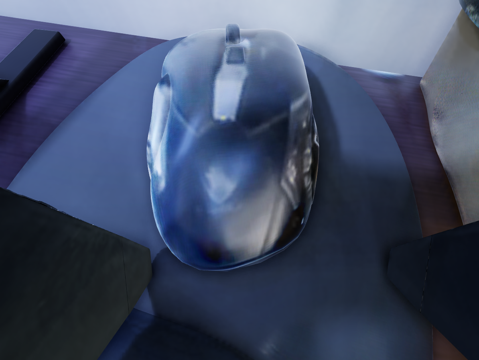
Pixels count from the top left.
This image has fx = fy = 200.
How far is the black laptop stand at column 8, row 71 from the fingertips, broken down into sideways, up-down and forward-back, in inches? I'd say 5.6 inches to the left, 2.9 inches up and 2.0 inches forward.
